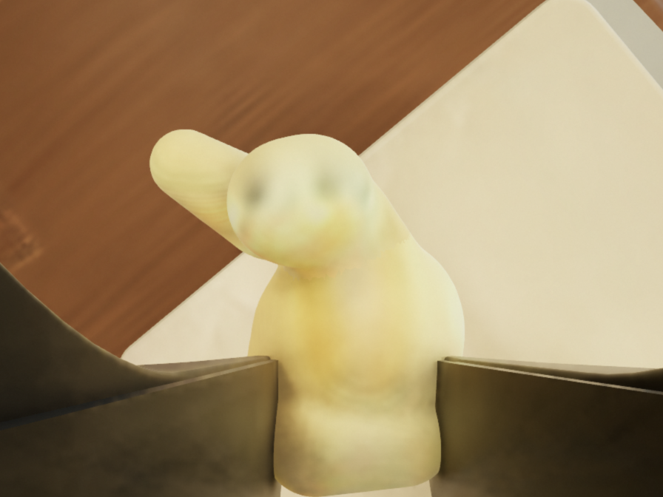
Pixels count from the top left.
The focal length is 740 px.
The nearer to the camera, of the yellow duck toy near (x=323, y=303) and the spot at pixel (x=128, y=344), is the yellow duck toy near (x=323, y=303).
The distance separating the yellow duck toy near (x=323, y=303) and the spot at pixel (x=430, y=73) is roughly 21.0 centimetres.
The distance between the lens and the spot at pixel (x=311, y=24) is 28.4 centimetres.
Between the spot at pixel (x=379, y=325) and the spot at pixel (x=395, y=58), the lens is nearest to the spot at pixel (x=379, y=325).
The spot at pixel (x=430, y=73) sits 28.4 centimetres from the camera.
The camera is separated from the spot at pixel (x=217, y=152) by 10.1 centimetres.
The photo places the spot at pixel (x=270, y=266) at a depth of 18.2 centimetres.
